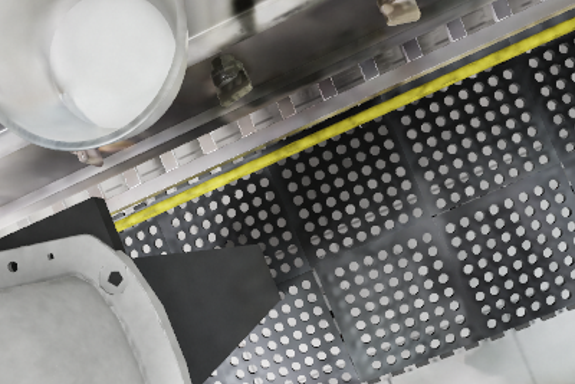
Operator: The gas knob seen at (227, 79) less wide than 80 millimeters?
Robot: Yes.
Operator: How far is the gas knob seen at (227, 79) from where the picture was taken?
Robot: Approximately 481 millimeters.
